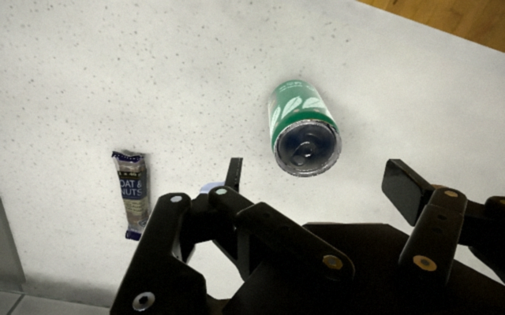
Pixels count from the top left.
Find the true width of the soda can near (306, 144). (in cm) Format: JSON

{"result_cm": 5.2}

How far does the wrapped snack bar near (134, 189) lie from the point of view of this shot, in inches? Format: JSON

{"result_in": 13.5}

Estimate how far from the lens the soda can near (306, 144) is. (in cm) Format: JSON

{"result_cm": 20.8}

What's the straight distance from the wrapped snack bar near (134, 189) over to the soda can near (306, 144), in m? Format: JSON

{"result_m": 0.245}

